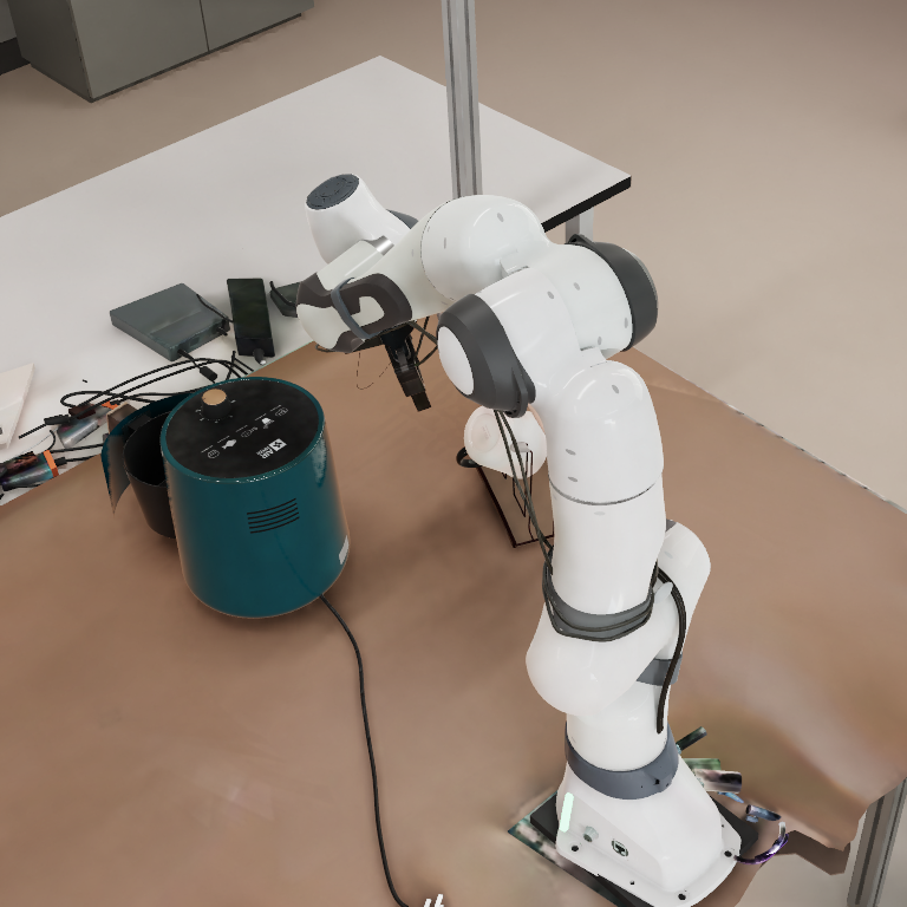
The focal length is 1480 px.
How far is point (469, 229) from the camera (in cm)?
141.1
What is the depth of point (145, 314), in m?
2.558
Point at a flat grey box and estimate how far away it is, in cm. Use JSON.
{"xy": [176, 315], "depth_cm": 255.1}
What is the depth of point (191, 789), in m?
1.824
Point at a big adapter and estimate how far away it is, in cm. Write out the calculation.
Location: (243, 300)
Opposite edges: (232, 320), (269, 315)
Apparent span = sqrt((269 - 232)^2 + (320 - 315)^2) = 37 px
True span ≈ 6.2 cm
Distance from the camera = focal length * true span / apparent span = 1480 * 6.2 / 37 = 248.0 cm
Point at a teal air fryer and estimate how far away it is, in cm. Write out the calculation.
Location: (233, 490)
Opposite edges: (202, 388), (251, 618)
Apparent span = sqrt((251 - 202)^2 + (618 - 388)^2) = 235 px
True span ≈ 31.6 cm
Distance from the camera = focal length * true span / apparent span = 1480 * 31.6 / 235 = 199.0 cm
